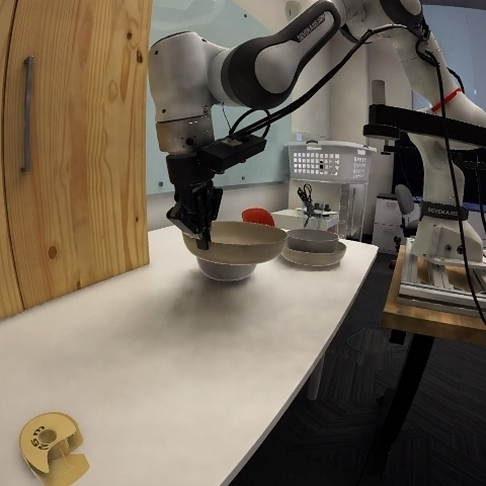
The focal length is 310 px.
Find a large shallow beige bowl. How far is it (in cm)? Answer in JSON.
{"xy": [288, 255], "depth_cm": 90.8}
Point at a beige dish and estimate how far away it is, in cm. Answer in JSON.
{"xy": [238, 239], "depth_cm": 73.2}
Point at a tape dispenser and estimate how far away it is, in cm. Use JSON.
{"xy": [36, 443], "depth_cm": 23.3}
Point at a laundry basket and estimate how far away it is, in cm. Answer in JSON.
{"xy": [347, 168], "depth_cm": 210.2}
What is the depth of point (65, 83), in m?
0.551
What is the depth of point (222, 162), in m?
0.383
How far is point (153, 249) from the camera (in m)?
1.044
